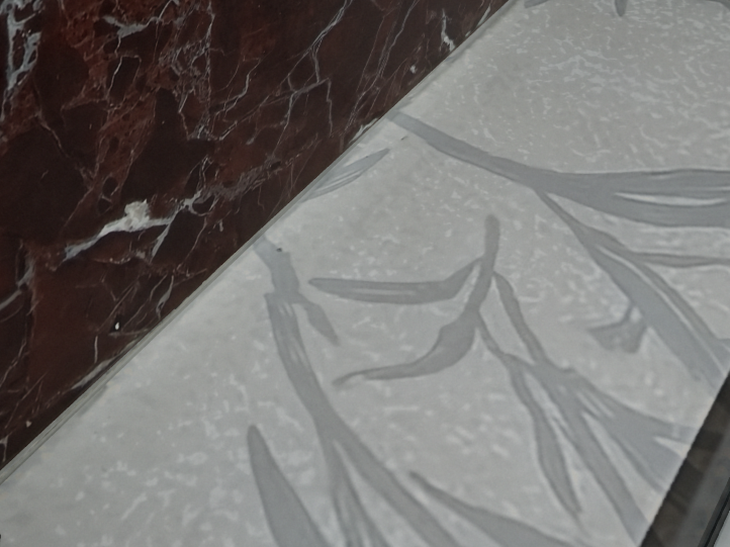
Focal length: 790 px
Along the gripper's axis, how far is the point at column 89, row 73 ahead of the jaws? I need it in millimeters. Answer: approx. 333 millimeters
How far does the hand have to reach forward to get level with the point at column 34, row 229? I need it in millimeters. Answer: approx. 342 millimeters
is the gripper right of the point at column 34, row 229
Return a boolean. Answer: true
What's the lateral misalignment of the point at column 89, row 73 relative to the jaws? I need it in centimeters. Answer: left 13.7 centimeters
